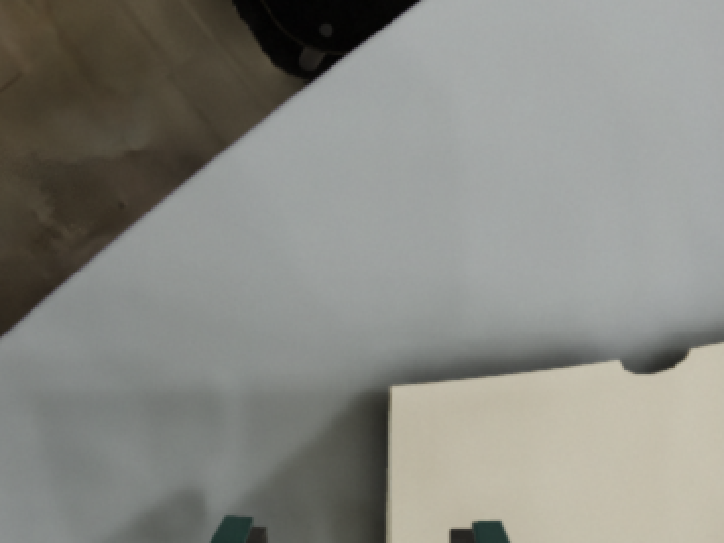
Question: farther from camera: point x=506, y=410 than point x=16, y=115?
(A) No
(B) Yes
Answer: A

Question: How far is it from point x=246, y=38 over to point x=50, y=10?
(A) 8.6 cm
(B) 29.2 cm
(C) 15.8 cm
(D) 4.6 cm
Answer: B

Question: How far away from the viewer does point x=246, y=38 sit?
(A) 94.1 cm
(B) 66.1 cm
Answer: A

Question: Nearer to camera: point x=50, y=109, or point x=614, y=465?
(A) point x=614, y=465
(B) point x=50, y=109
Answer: A

